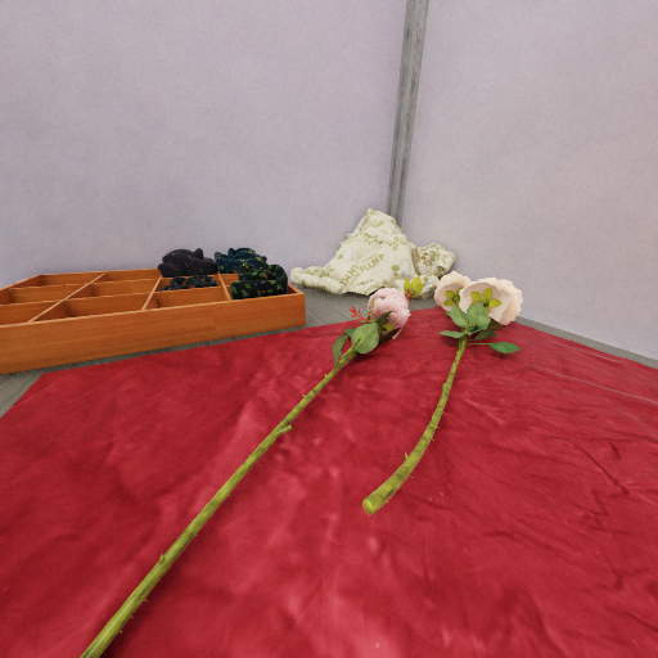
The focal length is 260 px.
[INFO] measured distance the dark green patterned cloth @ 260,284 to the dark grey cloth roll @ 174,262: 8.1 inches
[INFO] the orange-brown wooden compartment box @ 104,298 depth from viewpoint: 12.0 inches
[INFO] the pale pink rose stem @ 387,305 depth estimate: 11.2 inches
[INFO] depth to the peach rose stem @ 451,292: 14.8 inches
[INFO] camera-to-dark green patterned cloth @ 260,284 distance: 11.9 inches
